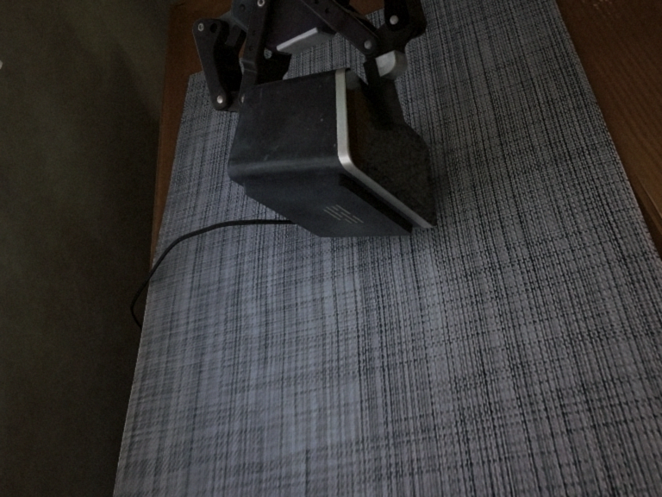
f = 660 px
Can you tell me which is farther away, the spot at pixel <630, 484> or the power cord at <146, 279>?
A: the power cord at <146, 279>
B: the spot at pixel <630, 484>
A
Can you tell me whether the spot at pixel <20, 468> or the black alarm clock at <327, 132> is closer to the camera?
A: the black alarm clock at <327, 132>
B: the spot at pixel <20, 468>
A
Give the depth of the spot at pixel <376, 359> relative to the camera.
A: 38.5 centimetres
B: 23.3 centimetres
A
